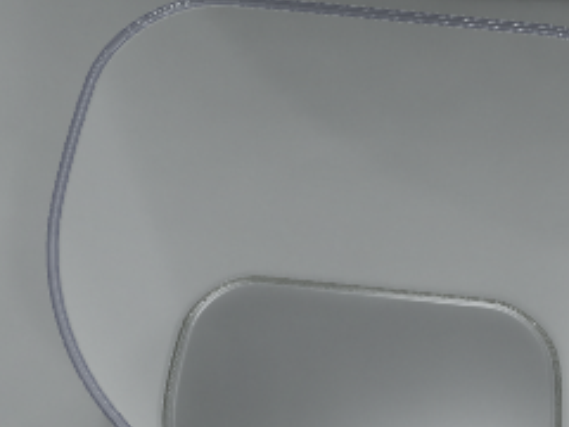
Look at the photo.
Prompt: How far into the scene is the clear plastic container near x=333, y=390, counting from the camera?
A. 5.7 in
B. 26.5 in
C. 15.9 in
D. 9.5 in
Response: D

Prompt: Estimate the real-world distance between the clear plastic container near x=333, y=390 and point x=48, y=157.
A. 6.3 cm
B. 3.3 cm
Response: A

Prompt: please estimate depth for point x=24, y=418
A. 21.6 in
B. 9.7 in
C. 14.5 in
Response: B

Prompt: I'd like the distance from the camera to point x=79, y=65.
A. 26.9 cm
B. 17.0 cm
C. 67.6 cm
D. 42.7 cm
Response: A

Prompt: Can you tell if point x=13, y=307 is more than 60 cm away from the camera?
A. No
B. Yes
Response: A

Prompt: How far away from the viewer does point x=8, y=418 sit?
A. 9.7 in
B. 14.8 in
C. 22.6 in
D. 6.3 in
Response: A

